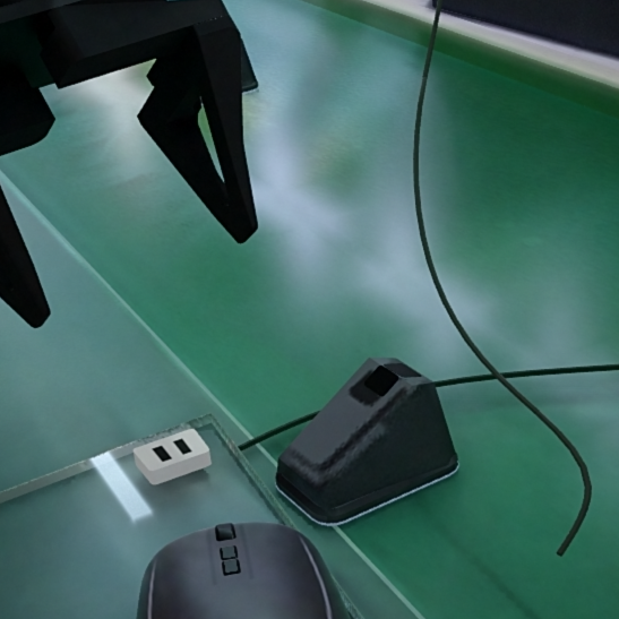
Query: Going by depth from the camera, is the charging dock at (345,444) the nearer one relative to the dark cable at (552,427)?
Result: no
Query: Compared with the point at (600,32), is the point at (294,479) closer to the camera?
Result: yes
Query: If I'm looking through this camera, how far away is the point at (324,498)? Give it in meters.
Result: about 0.513 metres
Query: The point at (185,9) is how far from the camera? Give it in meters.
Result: about 0.488 metres
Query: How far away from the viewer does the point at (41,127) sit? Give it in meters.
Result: about 0.498 metres
